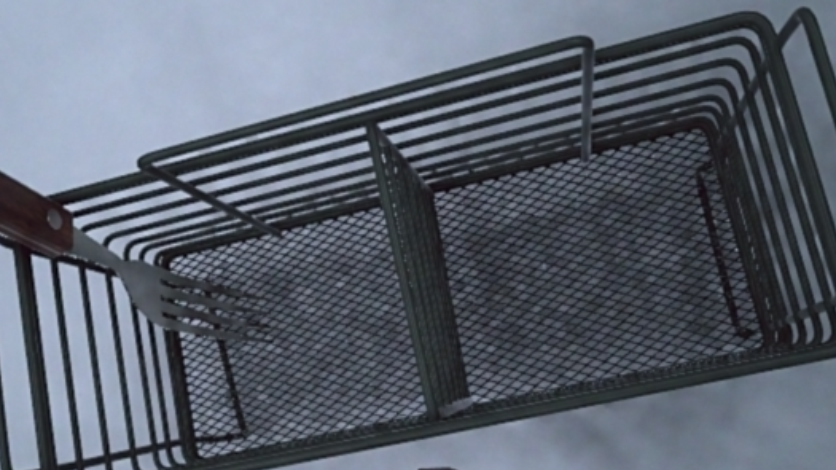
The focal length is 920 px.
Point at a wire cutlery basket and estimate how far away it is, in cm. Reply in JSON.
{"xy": [422, 244], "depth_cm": 28.1}
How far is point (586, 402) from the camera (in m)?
0.215
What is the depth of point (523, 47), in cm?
35.9
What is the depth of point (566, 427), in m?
0.339
